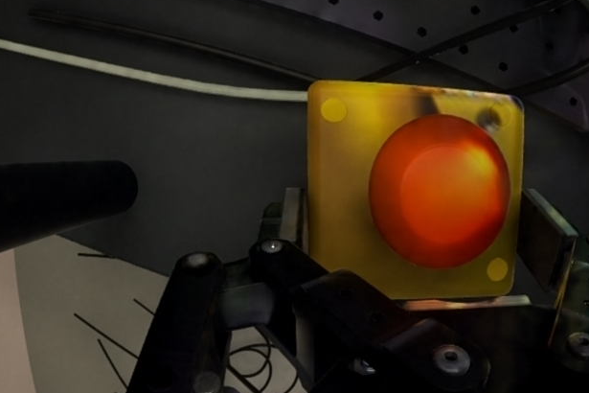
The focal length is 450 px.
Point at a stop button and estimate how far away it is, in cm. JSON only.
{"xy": [387, 191], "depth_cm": 10.6}
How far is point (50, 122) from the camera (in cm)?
23.6
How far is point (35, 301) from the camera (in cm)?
100.5
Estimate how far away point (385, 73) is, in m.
0.216
